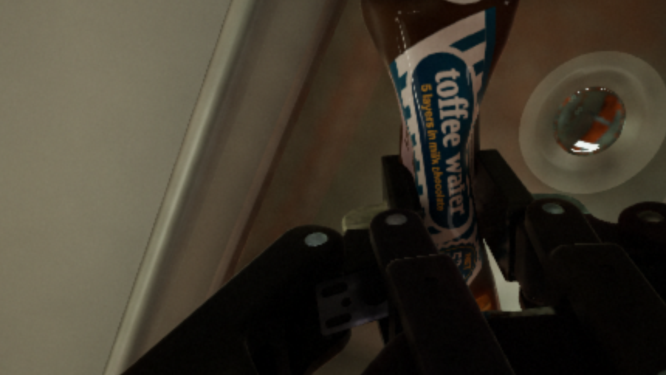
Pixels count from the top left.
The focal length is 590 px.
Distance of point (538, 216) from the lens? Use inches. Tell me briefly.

From where the picture was taken, point (538, 216) is about 4.9 inches away.

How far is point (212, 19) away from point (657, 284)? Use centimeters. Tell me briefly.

The Euclidean distance from point (212, 19) to point (657, 284) measures 17.4 centimeters.

